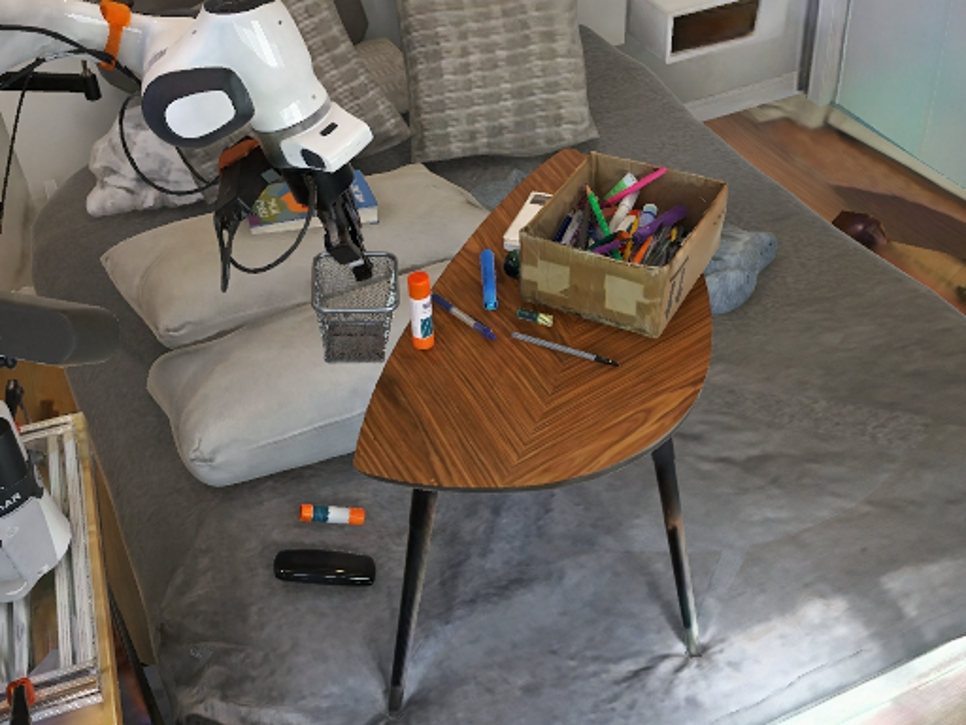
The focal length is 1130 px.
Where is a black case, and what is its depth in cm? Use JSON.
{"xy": [334, 571], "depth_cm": 173.8}
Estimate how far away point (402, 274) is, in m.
2.13
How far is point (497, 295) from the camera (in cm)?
152.7
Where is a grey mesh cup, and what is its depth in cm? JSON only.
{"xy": [353, 344], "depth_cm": 136.3}
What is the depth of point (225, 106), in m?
1.13
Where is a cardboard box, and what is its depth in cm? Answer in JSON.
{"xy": [617, 303], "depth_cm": 143.4}
